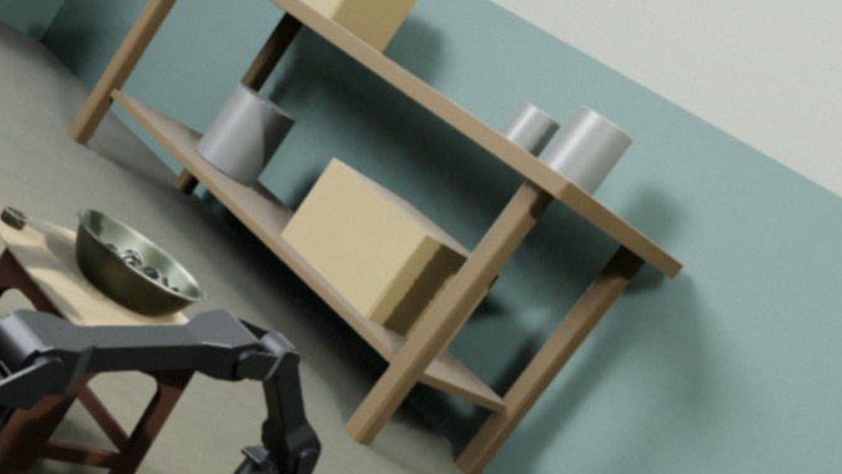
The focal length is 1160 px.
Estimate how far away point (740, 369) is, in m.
2.817
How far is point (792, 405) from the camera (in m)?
2.718
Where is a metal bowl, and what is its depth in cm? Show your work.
Pixel: (146, 293)
Endpoints: (76, 234), (187, 307)
Apparent size = sqrt((187 - 76)**2 + (307 - 234)**2) = 133 px
Actual size ~ 17.8 cm
Depth = focal length * actual size / apparent size = 1160 * 17.8 / 133 = 155.2 cm
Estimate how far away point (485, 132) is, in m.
2.645
